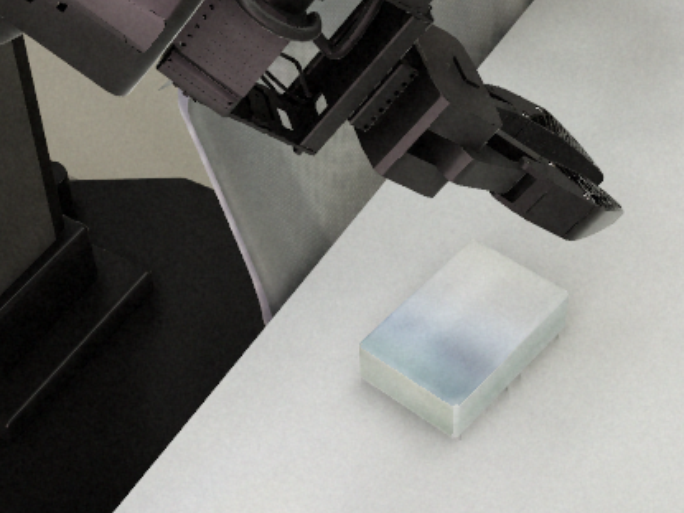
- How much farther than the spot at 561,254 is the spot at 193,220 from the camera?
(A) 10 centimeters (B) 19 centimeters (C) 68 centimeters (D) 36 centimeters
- C
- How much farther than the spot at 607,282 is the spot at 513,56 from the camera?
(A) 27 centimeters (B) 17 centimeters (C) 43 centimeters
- B
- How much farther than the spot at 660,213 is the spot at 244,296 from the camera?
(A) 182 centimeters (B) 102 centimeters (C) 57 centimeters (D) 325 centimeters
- C
